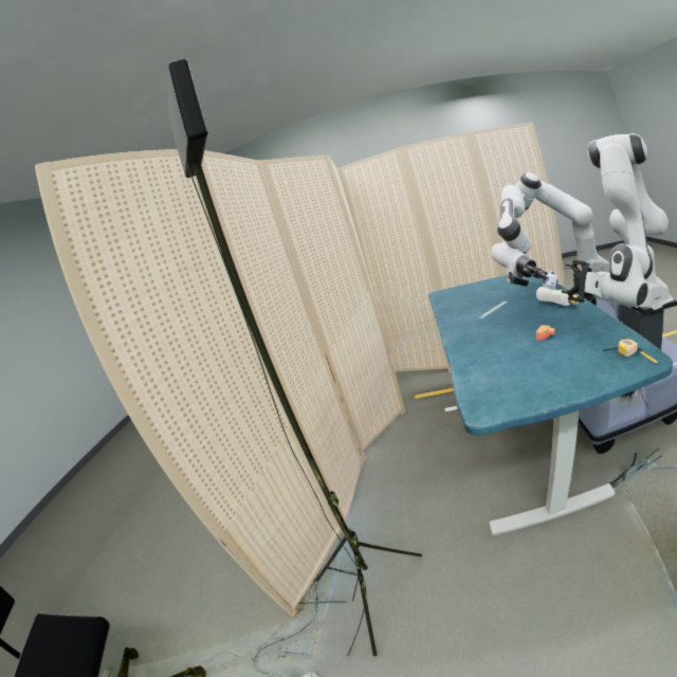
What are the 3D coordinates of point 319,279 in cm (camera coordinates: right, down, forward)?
(-9.3, -29.3, 167.1)

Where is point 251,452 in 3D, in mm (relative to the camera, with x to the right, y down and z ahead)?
(-285, 372, 1039)

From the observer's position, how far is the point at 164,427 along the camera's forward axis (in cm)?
77.5

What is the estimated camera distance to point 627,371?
71.6 cm

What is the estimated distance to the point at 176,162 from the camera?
0.858 metres

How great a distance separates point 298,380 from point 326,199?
3.247 ft

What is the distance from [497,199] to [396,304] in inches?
42.30

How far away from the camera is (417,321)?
8.116 feet

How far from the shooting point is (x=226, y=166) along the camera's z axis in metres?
1.105

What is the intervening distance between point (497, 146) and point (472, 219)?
57.2 cm

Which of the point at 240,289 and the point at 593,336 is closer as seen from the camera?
the point at 240,289

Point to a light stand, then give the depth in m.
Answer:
(188, 139), 0.491 m

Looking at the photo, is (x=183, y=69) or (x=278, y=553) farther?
(x=278, y=553)

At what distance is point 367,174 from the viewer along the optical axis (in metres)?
2.181

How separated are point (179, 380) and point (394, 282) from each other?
1852 millimetres

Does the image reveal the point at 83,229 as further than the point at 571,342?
No

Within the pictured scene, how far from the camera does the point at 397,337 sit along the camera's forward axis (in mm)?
2567

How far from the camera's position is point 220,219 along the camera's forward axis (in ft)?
3.342
